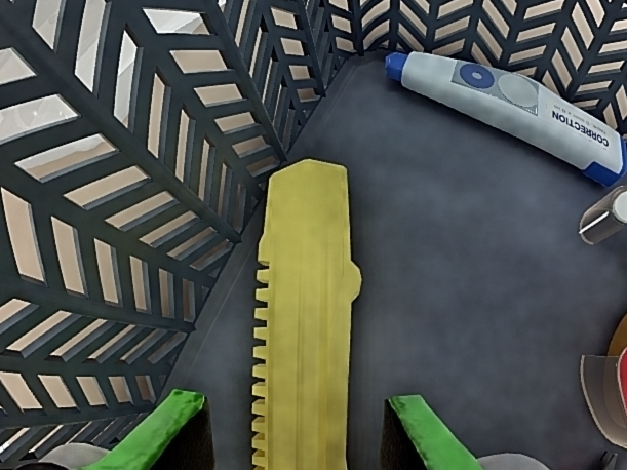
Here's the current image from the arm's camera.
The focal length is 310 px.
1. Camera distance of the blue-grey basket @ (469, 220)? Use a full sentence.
The distance between the lens and the blue-grey basket @ (469, 220) is 9.6 cm.
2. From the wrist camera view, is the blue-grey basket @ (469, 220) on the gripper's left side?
No
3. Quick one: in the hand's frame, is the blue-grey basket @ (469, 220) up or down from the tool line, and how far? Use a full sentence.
In the gripper frame, the vertical correction needed to align with the blue-grey basket @ (469, 220) is 5.3 cm up.
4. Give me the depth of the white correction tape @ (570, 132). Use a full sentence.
Along the camera's viewing axis, the white correction tape @ (570, 132) is 8.2 cm out.
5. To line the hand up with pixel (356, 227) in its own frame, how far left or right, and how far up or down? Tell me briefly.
Move 1.8 cm right and 5.2 cm up.
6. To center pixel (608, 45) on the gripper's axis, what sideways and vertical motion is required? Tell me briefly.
Go 21.0 cm right and 17.7 cm up.
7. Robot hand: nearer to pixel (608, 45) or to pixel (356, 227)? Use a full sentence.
Relative to the fingertips, the closer of pixel (608, 45) and pixel (356, 227) is pixel (356, 227).
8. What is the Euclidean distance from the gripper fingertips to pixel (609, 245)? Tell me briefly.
Pixel (609, 245) is located 12.7 cm from the end effector's fingertips.
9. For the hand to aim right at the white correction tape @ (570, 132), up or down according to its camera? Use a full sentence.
In the gripper's camera frame, the direction toward the white correction tape @ (570, 132) is up.
